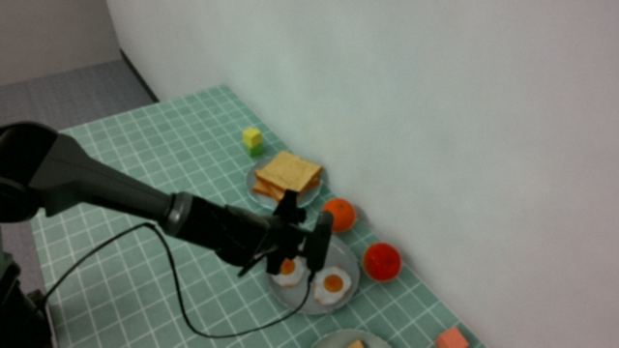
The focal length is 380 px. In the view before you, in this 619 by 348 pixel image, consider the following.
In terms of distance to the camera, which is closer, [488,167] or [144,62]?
[488,167]

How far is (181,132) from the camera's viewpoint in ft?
3.41

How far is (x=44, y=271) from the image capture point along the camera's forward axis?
719 millimetres

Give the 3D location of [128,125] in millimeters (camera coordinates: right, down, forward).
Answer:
(-503, -136, 1052)

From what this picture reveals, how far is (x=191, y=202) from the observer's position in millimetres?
445

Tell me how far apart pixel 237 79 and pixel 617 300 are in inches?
39.95

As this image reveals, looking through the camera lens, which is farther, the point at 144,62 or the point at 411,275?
the point at 144,62

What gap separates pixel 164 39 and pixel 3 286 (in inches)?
53.81

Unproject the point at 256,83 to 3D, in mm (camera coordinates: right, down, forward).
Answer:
(-146, -250, 1049)

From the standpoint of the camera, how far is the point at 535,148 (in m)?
0.46

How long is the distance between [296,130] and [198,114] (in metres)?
0.33

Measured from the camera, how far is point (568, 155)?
430 mm

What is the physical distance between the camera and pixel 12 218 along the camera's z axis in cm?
37.1

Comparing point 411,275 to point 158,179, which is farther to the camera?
point 158,179

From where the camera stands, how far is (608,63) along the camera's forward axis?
1.204ft

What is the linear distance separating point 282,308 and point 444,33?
0.52 meters

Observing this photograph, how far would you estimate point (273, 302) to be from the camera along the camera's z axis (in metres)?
0.70
